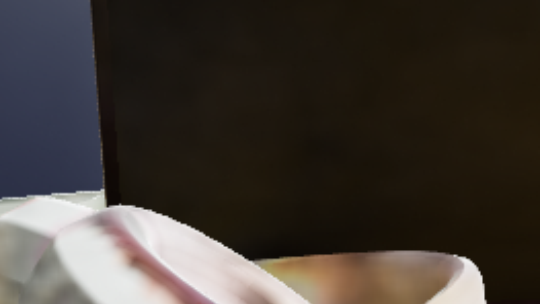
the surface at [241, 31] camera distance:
29.5 cm.
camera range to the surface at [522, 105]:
32.5 cm.
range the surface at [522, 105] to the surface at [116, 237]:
20.5 cm.
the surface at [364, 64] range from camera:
30.8 cm.
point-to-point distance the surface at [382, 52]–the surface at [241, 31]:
5.2 cm.
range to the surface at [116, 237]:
16.5 cm.
